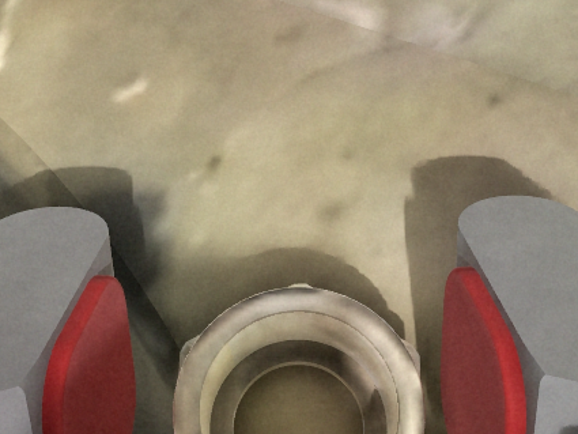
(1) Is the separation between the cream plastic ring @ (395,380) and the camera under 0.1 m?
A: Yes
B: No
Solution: B
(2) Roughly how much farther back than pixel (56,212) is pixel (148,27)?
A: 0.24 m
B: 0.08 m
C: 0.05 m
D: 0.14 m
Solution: C
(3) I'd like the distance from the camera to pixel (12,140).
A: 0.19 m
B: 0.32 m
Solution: A
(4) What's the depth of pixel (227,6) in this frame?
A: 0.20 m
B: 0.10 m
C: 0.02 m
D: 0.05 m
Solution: A
